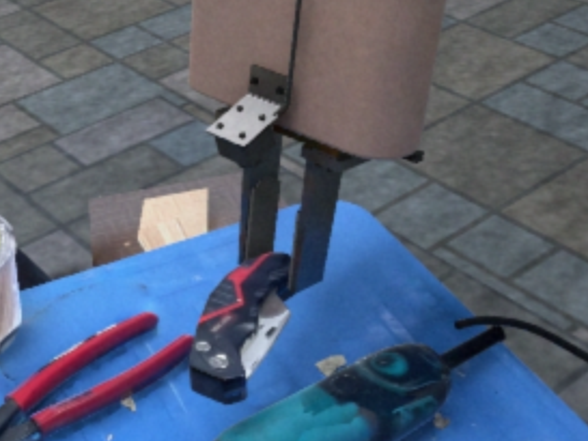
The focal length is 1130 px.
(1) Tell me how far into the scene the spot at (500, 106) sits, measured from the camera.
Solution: 199.7 cm.
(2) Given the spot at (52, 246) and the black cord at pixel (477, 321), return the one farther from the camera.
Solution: The spot at (52, 246).
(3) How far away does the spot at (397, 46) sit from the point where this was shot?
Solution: 55.0 cm.
